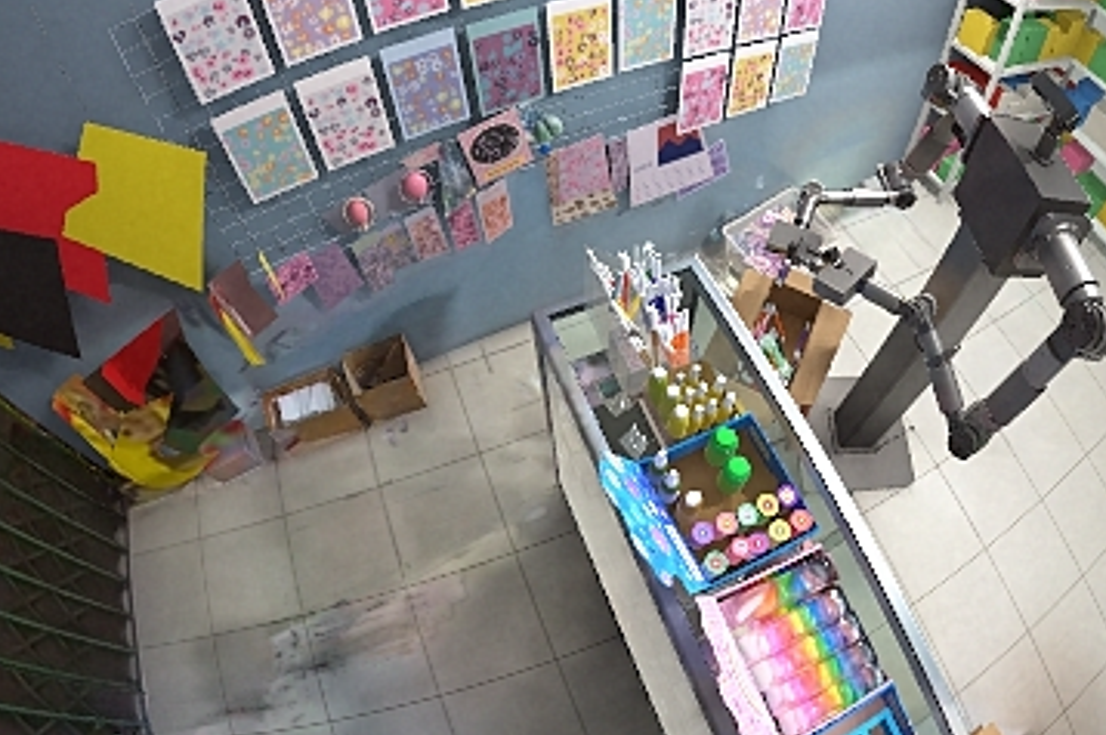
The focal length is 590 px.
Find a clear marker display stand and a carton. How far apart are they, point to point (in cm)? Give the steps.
Clear marker display stand: pixel (631, 353), depth ≈ 96.1 cm
Carton: pixel (329, 421), depth ≈ 214.2 cm
Difference across the image ≈ 98.6 cm
Depth difference = 214.2 - 96.1 = 118.1 cm
Distance = √(difference across the image² + depth difference²) = √(98.6² + 118.1²) = 153.8 cm
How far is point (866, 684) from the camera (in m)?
0.677
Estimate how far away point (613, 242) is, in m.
2.369
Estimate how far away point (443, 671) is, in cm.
170.3
